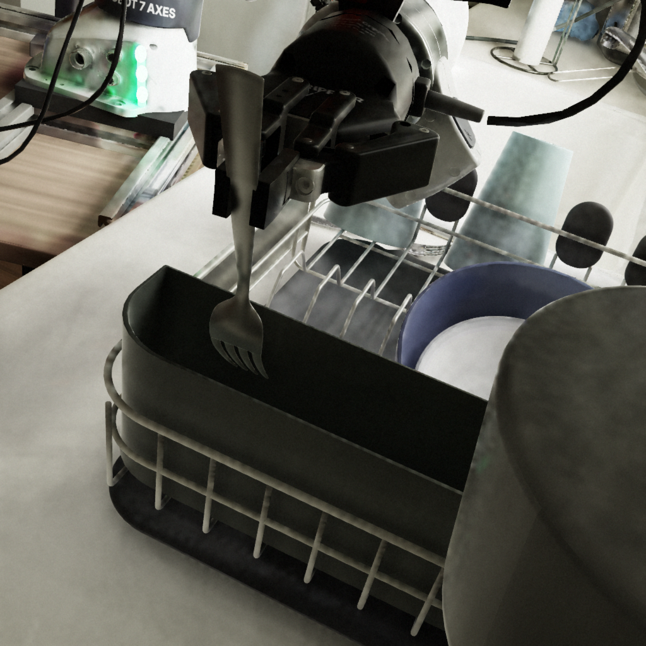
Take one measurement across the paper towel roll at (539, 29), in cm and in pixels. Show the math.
Physical size ≈ 5.0 cm
Edges: (524, 24), (551, 34)
Size in the image = √((551 - 524)² + (34 - 24)²) = 29 px
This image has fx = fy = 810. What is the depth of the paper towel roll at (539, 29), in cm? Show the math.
Depth = focal length × physical size / size in the image = 810 × 5.0 / 29 = 139.7 cm
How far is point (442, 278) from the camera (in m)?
0.514
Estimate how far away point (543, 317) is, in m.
0.204
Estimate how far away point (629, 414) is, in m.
0.179
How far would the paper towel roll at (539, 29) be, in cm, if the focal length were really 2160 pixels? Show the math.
Depth = focal length × physical size / size in the image = 2160 × 5.0 / 29 = 372.4 cm
